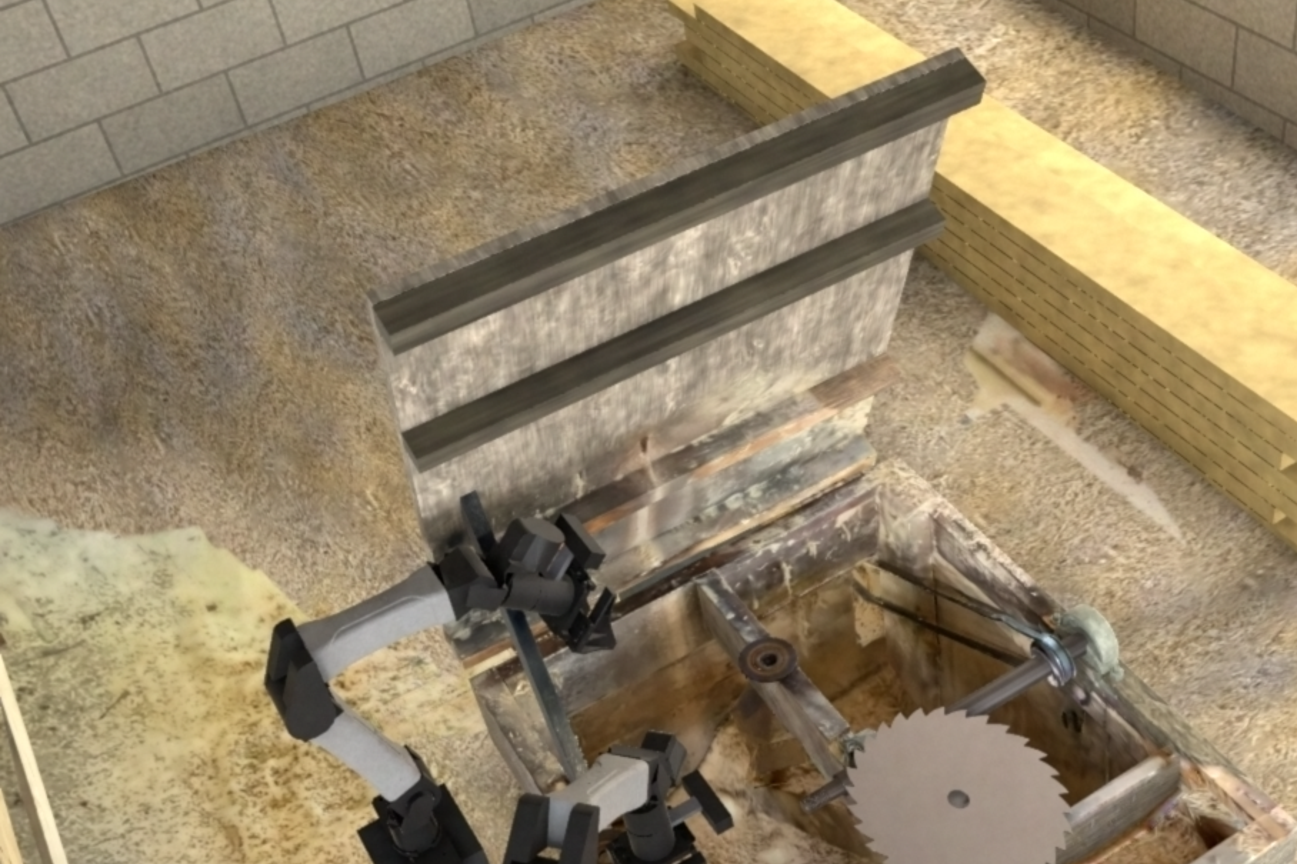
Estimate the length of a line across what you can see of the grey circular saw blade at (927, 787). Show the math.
True size ≈ 29.5 cm
Opposite edges: (854, 751), (1055, 852)
Size in the image = √((1055 − 854)² + (852 − 751)²) = 225 px
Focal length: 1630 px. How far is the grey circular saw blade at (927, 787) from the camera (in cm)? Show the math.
Depth = focal length × true size ÷ size in the image = 1630 × 29.5 ÷ 225 = 213.7 cm
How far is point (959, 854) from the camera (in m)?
2.114
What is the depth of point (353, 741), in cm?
209.3
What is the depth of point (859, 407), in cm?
262.1
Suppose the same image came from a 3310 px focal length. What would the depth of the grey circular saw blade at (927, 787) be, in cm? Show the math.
Depth = focal length × true size ÷ size in the image = 3310 × 29.5 ÷ 225 = 434.0 cm
